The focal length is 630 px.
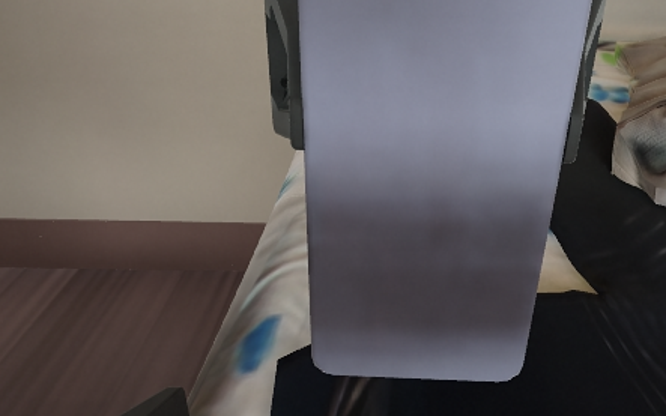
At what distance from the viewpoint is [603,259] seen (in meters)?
0.40

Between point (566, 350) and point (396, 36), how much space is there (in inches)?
9.13

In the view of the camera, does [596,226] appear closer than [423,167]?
No

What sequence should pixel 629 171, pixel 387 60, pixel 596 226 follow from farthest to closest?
pixel 629 171 > pixel 596 226 > pixel 387 60

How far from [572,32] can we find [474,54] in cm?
2.5

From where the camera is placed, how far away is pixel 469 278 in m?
0.19

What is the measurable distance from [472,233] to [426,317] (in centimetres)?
3.5

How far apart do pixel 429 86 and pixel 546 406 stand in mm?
195

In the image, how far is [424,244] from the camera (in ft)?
0.61

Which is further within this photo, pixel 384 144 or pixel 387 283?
pixel 387 283

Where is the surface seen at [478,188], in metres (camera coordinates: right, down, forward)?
(0.041, -0.006, 0.175)

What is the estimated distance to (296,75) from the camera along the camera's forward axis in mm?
176

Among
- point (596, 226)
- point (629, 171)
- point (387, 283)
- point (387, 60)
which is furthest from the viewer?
point (629, 171)

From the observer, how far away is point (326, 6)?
155 millimetres

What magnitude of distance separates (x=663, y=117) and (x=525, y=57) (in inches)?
15.48

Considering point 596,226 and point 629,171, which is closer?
point 596,226

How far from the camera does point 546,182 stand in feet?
0.56

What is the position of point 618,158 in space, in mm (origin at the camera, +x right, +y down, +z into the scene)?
(236, -41, 497)

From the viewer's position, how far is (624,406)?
0.939 ft

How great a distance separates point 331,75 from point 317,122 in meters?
0.01

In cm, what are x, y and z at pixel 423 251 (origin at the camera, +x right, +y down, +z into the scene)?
(2.7, 1.3, 18.8)

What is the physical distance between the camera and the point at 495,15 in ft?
0.49

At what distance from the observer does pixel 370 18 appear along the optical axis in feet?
0.51
